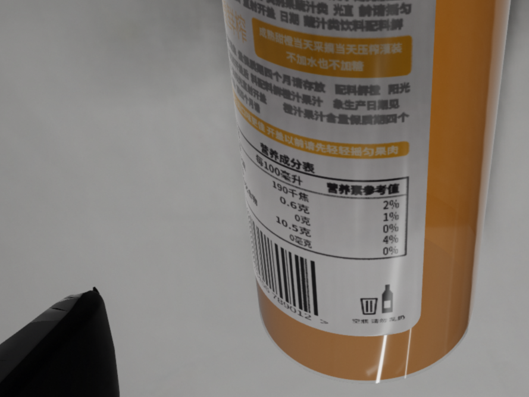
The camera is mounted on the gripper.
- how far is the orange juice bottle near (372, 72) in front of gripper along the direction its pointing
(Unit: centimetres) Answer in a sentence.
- Only counting the approach direction, the orange juice bottle near (372, 72) is forward of the fingertip plane by 2.1 cm.
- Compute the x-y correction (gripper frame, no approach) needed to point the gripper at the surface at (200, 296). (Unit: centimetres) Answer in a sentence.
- The in-plane displacement from the gripper axis to the surface at (200, 296) amounts to 5.2 cm left and 5.9 cm down.
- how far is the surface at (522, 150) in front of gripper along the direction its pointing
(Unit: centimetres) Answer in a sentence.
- Only counting the approach direction, the surface at (522, 150) is forward of the fingertip plane by 8.0 cm.
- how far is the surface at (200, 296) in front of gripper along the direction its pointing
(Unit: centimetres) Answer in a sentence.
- Only counting the approach direction, the surface at (200, 296) is forward of the fingertip plane by 10.3 cm.
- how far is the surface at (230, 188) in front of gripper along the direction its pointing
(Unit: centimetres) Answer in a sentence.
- Only counting the approach direction, the surface at (230, 188) is forward of the fingertip plane by 9.2 cm.
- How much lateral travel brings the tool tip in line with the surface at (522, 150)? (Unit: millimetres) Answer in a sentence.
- The left/right gap between the gripper fingers and the surface at (522, 150) measures 37 mm right.
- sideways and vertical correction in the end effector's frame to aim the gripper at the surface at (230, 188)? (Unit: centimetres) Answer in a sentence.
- The in-plane displacement from the gripper axis to the surface at (230, 188) amounts to 3.8 cm left and 1.7 cm down.
